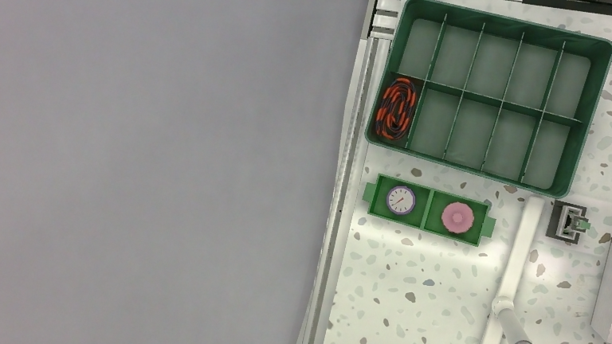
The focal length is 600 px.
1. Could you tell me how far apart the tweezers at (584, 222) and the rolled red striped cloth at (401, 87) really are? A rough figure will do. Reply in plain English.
Going straight from the tweezers at (584, 222) to the rolled red striped cloth at (401, 87) covers 34 cm.
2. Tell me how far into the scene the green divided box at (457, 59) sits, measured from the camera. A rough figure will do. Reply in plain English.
The camera sees the green divided box at (457, 59) at a depth of 98 cm.
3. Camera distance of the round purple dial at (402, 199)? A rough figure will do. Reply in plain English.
Measured from the camera, the round purple dial at (402, 199) is 97 cm away.
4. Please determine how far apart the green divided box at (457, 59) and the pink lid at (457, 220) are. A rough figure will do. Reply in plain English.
Between the green divided box at (457, 59) and the pink lid at (457, 220), the distance is 26 cm.
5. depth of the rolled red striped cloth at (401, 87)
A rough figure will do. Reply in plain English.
The picture puts the rolled red striped cloth at (401, 87) at a depth of 95 cm.
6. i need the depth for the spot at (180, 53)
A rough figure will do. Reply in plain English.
In camera coordinates, the spot at (180, 53) has a depth of 48 cm.
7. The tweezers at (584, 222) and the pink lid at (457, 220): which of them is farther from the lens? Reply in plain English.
Checking the tweezers at (584, 222) against the pink lid at (457, 220), the farther from the camera turns out to be the pink lid.
